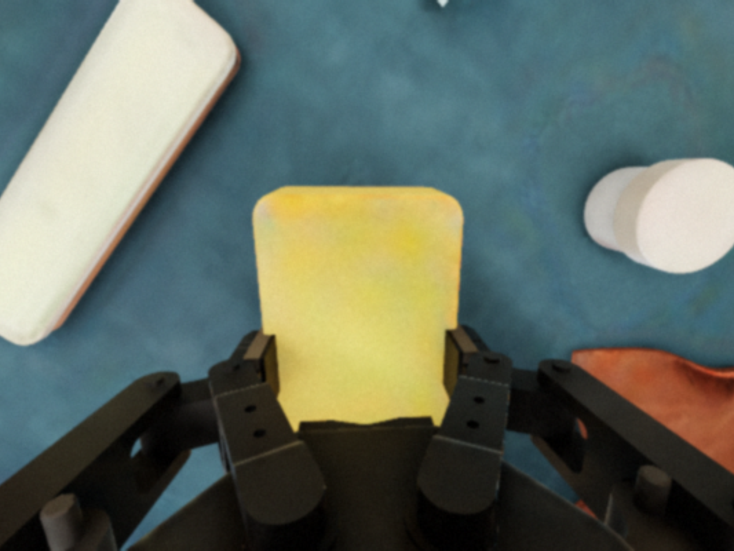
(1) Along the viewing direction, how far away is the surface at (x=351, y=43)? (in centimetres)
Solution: 19.3 cm.
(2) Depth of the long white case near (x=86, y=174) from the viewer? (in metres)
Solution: 0.187 m.
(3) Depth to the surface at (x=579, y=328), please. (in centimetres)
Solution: 23.9 cm.
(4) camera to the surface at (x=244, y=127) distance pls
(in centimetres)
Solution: 20.3 cm.
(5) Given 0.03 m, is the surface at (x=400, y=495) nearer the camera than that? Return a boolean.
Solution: False
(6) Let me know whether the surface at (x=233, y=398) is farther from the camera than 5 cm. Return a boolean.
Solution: True
